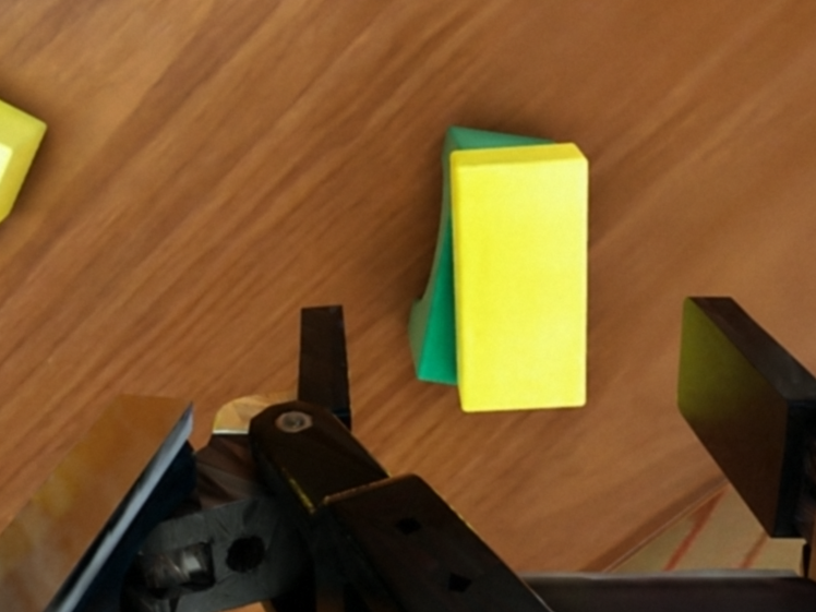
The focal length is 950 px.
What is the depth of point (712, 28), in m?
0.241
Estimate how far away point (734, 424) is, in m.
0.142
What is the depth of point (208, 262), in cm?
26.5
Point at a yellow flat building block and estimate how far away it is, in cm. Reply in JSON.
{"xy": [500, 206], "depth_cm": 21.0}
